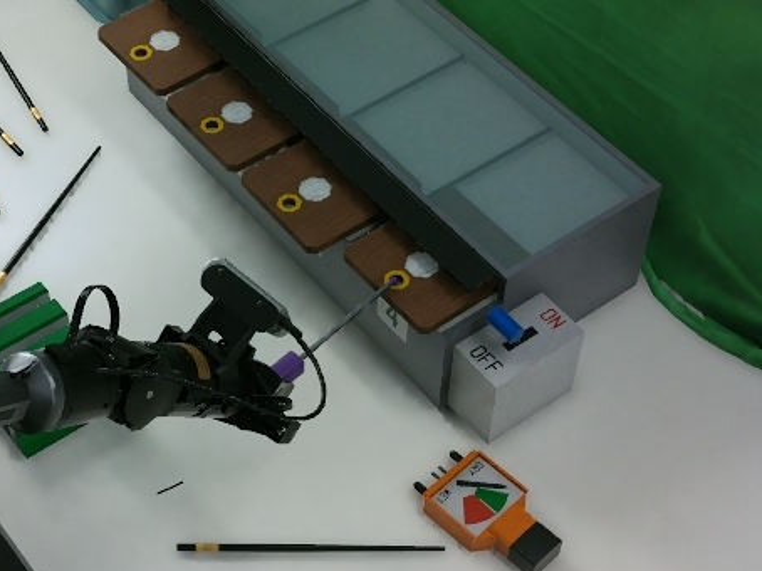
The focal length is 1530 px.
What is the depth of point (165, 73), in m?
1.554
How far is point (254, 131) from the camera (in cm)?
149.9
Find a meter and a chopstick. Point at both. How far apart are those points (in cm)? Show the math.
Meter: at (504, 521), depth ≈ 133.0 cm
Chopstick: at (319, 546), depth ≈ 134.1 cm
Offset in the image plane ≈ 16.2 cm
Depth offset = 134.1 − 133.0 = 1.1 cm
Total distance = √(offset in the image plane² + depth offset²) = √(16.2² + 1.1²) = 16.2 cm
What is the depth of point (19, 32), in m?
1.778
